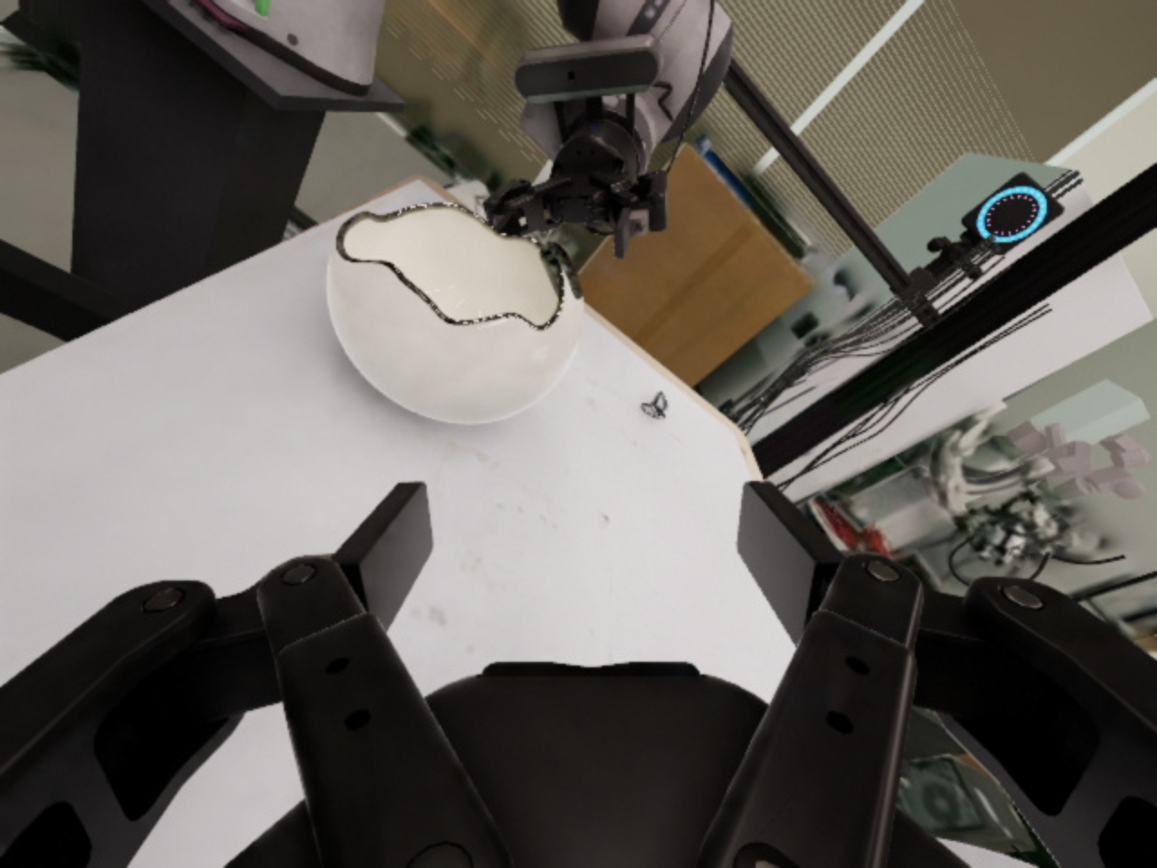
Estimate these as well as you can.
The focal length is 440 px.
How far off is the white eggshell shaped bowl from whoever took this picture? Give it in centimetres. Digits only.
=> 30.9
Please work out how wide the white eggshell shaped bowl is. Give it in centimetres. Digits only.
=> 12.0
